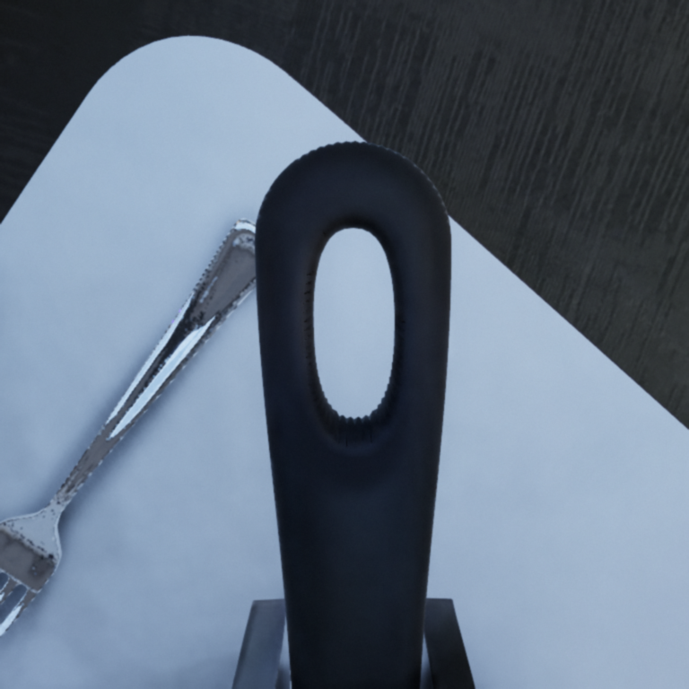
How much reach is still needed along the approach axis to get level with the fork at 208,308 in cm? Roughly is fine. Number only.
9
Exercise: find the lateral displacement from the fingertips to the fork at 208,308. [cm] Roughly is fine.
left by 4
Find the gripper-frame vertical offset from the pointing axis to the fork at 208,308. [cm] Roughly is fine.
up by 5
